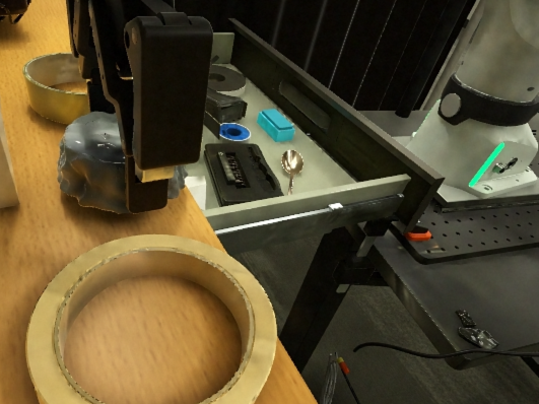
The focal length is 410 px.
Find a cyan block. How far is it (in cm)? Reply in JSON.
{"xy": [273, 126], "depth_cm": 63.9}
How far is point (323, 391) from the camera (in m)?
0.956
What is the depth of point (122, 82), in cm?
17.9
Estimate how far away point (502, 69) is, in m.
0.545
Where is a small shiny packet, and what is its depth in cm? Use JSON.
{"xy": [476, 338], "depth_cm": 47.7}
